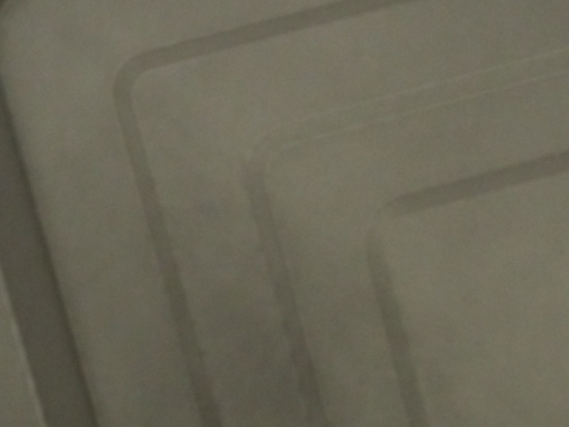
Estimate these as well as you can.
(1) In three-dimensional space, how far apart are the spot at 496,283 and the spot at 47,141?
Solution: 10.2 centimeters
(2) Give the depth of the spot at 51,124 relative to the camera.
Solution: 23.6 centimeters
(3) Measure how far the spot at 520,327 and the spot at 220,136 are from each other.
Solution: 7.9 centimeters
(4) i need the depth for the spot at 496,283
Solution: 24.2 centimeters
(5) From this vantage point, how far off is the spot at 220,136?
Solution: 23.7 centimeters
